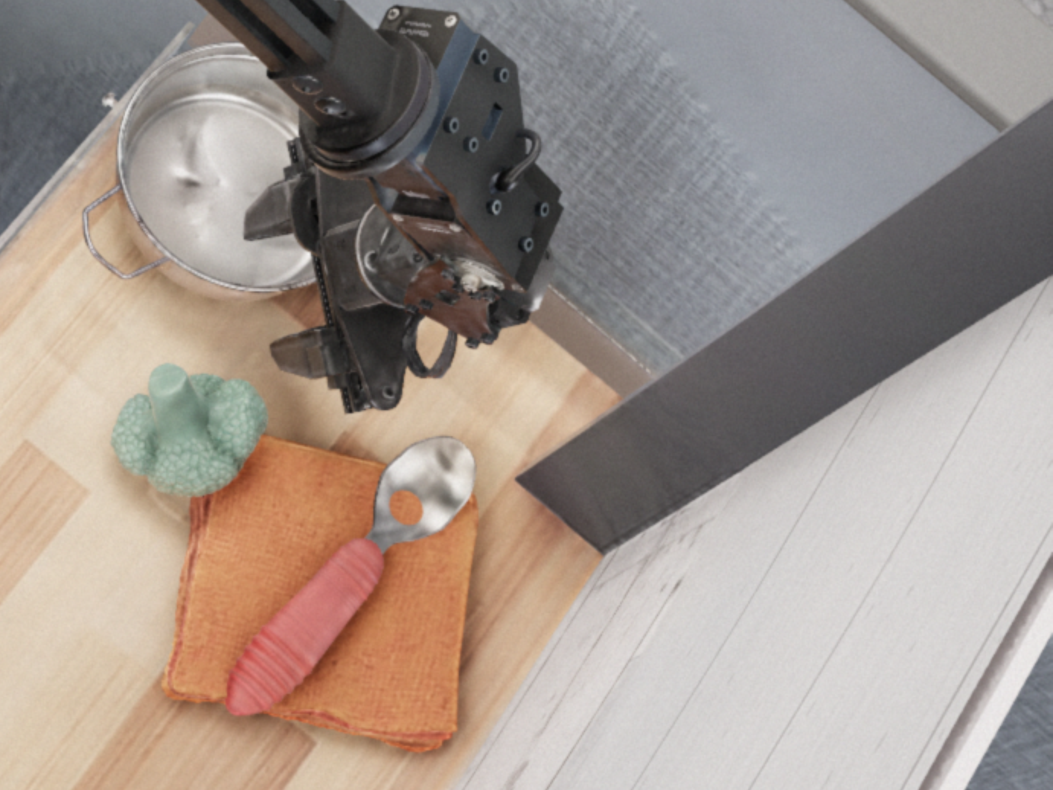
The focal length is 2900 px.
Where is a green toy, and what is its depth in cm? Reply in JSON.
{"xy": [177, 415], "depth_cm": 103.0}
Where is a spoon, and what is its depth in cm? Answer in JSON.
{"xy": [275, 655], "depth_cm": 103.4}
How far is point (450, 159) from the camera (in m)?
0.872
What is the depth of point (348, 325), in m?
1.017
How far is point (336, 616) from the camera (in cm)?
104.6
